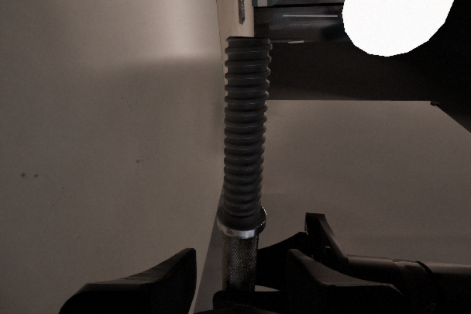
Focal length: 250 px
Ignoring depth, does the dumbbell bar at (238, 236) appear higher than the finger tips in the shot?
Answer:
Yep.
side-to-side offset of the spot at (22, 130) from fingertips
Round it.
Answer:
Something like 15 cm to the left.
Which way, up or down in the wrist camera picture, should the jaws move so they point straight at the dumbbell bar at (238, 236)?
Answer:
Camera frame says up.
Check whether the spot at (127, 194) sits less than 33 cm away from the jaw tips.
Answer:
yep
